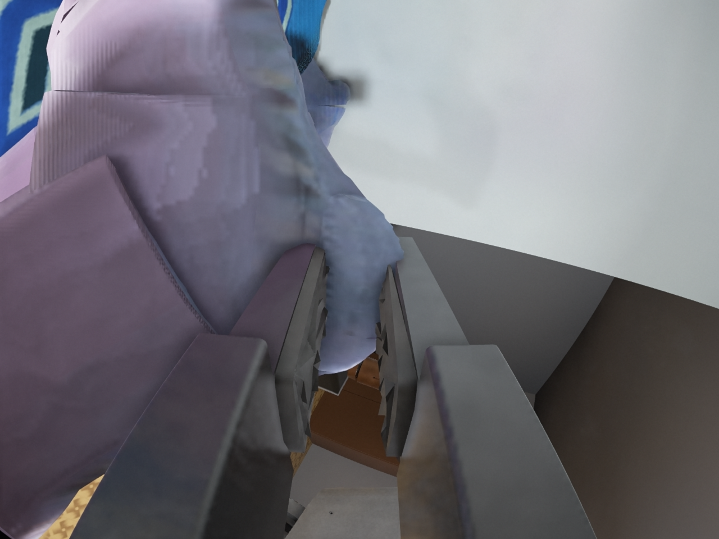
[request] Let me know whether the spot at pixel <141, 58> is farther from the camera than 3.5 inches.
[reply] no
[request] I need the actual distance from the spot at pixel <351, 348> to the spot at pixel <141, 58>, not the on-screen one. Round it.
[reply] 3 inches
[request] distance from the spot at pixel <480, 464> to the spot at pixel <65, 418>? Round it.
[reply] 2 inches
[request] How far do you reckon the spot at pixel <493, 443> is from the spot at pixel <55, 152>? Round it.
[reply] 3 inches
